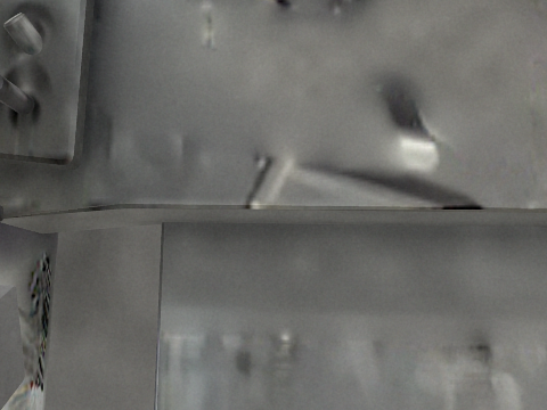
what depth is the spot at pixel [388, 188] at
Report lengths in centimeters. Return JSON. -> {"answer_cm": 19.3}
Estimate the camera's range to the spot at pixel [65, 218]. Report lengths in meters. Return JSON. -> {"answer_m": 0.203}
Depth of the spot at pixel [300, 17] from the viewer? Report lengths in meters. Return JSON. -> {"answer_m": 0.202}
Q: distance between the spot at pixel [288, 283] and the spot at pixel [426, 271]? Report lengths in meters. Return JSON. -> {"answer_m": 0.054}
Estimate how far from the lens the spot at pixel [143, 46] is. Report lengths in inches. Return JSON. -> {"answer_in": 7.9}
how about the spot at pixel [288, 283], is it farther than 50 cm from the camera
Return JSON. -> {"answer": false}
